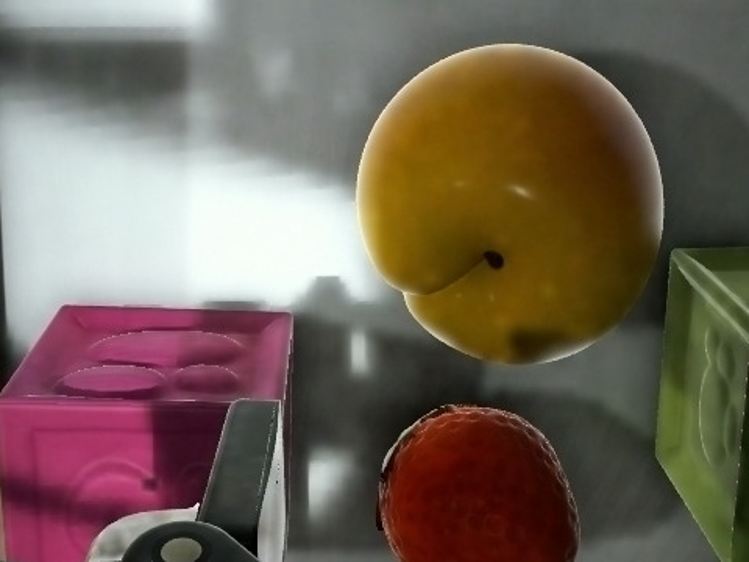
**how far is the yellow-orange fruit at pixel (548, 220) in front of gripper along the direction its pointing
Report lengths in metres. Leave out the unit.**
0.031

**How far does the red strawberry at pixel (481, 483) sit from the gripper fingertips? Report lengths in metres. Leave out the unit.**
0.065

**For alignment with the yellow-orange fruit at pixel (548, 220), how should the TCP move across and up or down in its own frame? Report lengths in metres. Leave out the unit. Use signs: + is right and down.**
(0.001, -0.023)

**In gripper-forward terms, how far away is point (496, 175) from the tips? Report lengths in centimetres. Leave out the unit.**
3.3

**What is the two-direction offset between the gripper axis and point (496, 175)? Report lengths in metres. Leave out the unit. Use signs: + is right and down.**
(-0.008, -0.031)

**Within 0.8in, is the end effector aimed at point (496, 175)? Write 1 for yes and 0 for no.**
0

